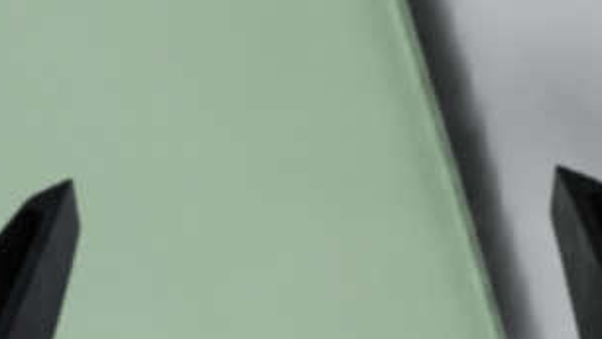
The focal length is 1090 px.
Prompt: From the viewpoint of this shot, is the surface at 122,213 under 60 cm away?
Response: Yes

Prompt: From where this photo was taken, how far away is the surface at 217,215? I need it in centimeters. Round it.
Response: I'd say 32 cm.

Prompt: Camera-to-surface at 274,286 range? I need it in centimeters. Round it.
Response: The surface at 274,286 sits about 33 cm away.

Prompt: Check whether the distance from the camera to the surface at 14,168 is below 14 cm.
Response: No

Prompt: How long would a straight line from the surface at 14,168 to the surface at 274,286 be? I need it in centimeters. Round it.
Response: ~9 cm

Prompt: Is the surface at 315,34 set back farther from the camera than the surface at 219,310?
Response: No

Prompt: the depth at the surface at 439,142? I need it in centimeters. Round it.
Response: It's 27 cm away.

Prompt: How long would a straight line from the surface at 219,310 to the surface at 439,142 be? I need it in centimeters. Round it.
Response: It comes to 11 cm.

